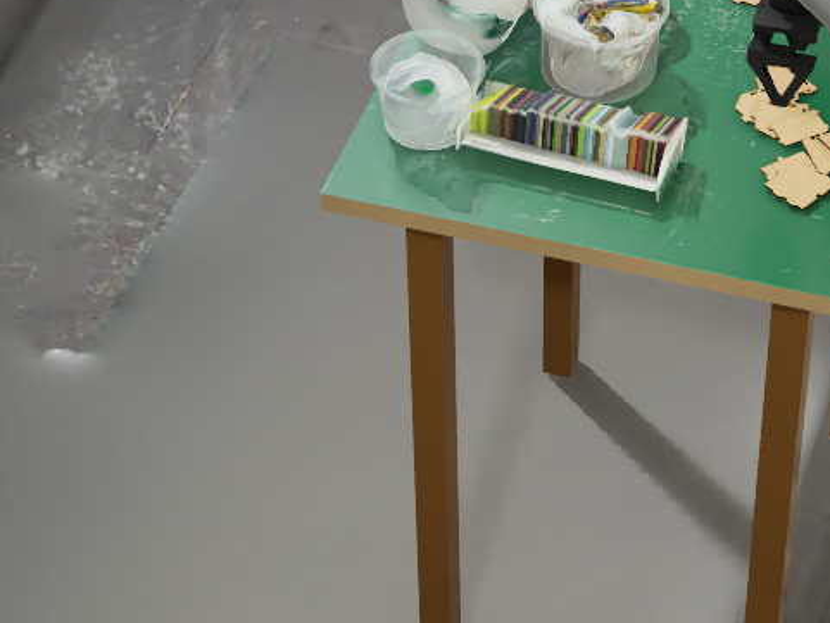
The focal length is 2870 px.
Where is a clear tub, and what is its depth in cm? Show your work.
Location: (390, 54)
Edge pixels: (427, 29), (427, 149)
Size in the image = 149 − 29 = 120 px
True size ≈ 13.1 cm
Distance = focal length × true size / size in the image = 2870 × 13.1 / 120 = 313.3 cm
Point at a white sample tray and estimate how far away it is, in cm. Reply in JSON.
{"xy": [661, 180], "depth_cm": 293.3}
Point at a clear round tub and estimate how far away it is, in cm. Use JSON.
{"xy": [565, 71], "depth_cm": 303.5}
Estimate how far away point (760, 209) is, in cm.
293.9
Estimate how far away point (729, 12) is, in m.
3.17
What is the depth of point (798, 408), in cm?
310.2
